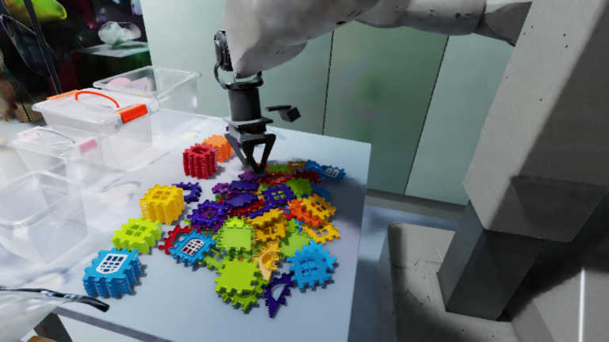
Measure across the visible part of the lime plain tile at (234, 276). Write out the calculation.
True span ≈ 4.7 cm
Edge pixels: (221, 275), (256, 278)
Apparent span = √((256 − 221)² + (278 − 275)²) = 35 px
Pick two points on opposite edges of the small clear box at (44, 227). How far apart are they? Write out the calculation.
True span ≈ 13.4 cm
Edge pixels: (44, 171), (44, 265)
Apparent span = 265 − 171 = 94 px
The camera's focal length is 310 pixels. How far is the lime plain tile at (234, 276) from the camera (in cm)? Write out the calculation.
Distance = focal length × true span ÷ apparent span = 310 × 4.7 ÷ 35 = 41.6 cm
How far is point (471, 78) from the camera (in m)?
1.087
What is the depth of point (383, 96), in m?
1.184
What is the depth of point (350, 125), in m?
1.272
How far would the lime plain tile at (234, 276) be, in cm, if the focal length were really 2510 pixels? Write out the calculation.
Distance = focal length × true span ÷ apparent span = 2510 × 4.7 ÷ 35 = 337.1 cm
